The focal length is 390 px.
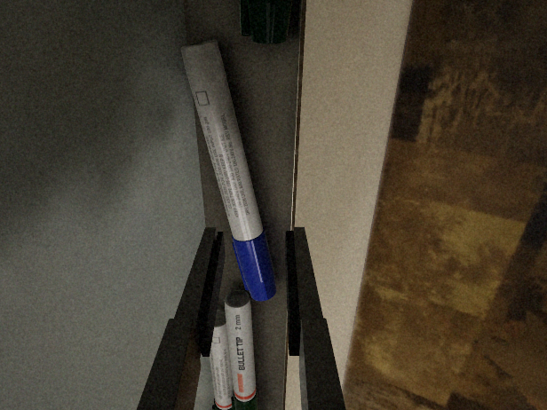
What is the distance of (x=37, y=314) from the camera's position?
140mm

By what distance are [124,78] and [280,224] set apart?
0.103 metres

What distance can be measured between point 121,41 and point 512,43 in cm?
88.6

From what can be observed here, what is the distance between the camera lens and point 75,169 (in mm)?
139

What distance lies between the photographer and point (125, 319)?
18.6cm

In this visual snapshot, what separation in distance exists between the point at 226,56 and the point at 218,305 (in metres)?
0.168

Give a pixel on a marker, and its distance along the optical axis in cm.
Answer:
(203, 68), 16.1 cm

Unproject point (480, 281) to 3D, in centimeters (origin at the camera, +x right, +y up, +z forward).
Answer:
(57.9, -21.4, 109.3)

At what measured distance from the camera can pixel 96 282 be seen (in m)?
0.162

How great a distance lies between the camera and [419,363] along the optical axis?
4.442 ft

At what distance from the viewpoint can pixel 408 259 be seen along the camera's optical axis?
1159 mm

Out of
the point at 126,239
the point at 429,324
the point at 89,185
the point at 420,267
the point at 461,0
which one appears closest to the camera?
the point at 89,185

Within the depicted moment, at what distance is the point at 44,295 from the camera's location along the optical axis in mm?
141

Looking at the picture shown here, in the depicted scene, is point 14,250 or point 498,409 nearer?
point 14,250

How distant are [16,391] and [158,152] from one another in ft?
0.345

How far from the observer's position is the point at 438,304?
119.6 centimetres

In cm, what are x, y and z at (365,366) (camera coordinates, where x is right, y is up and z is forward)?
(34.6, -60.6, 148.3)

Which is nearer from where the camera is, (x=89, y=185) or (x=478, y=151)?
(x=89, y=185)
